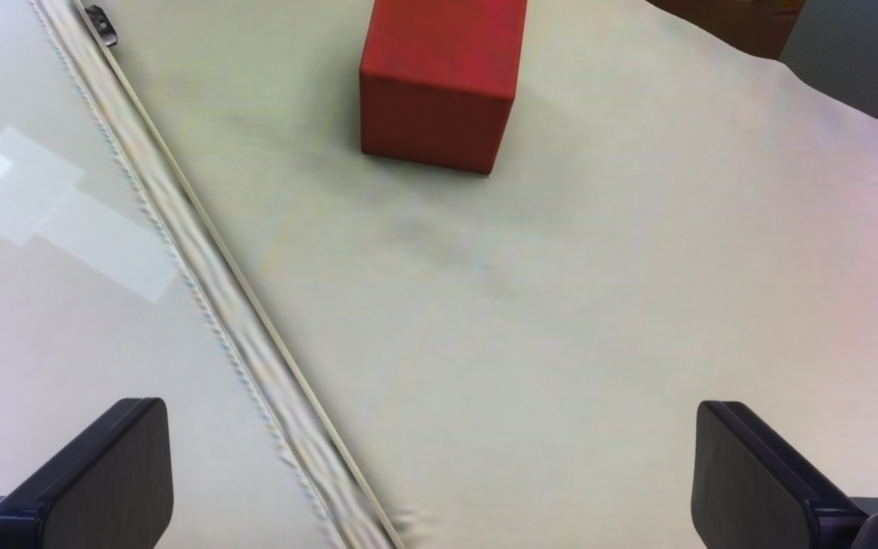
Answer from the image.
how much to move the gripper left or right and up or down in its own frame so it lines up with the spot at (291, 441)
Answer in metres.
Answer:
Move 0.043 m left and 0.038 m down.
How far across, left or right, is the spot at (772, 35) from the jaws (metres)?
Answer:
0.162 m right, approximately.
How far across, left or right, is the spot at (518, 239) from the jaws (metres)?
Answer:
0.031 m right, approximately.
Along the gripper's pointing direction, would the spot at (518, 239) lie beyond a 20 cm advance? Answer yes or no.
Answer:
no
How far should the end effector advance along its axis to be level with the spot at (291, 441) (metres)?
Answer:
Looks like 0.080 m.
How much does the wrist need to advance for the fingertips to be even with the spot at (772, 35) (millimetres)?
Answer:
Estimated 238 mm.
